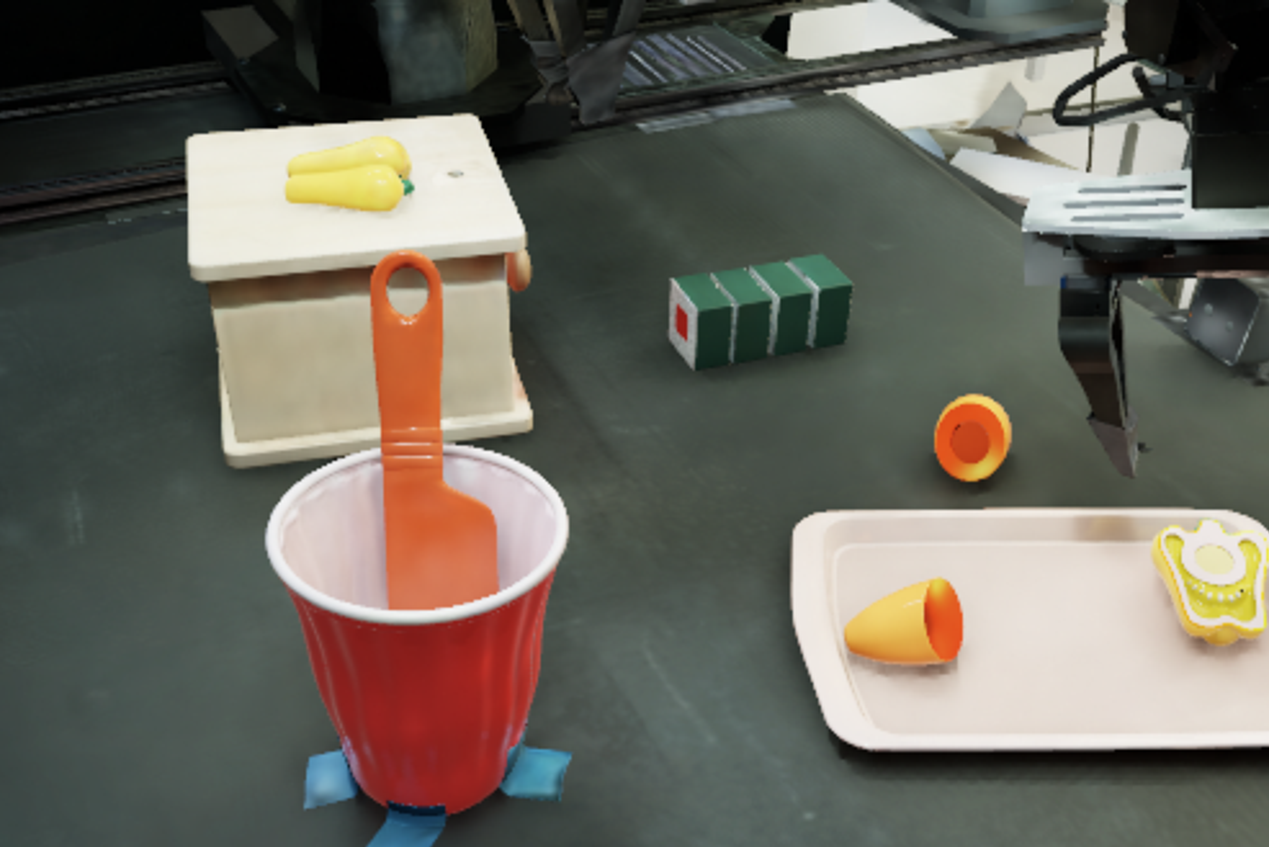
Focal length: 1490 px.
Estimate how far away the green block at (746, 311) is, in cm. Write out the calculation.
Physical span ≈ 5.1 cm
Edge pixels: (736, 268), (757, 359)
Span in pixels = √((757 − 736)² + (359 − 268)²) = 93 px
Depth = focal length × physical span / span in pixels = 1490 × 5.1 / 93 = 81.7 cm
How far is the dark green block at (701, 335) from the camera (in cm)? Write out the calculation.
Physical span ≈ 5.3 cm
Edge pixels: (701, 272), (701, 370)
Span in pixels = 370 − 272 = 98 px
Depth = focal length × physical span / span in pixels = 1490 × 5.3 / 98 = 80.6 cm
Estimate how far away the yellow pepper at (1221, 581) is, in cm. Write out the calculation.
Physical span ≈ 4.0 cm
Edge pixels: (1166, 581), (1263, 581)
Span in pixels = 1263 − 1166 = 97 px
Depth = focal length × physical span / span in pixels = 1490 × 4.0 / 97 = 61.4 cm
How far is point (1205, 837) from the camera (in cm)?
54.3
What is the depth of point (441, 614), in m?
0.463
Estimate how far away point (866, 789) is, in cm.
55.9
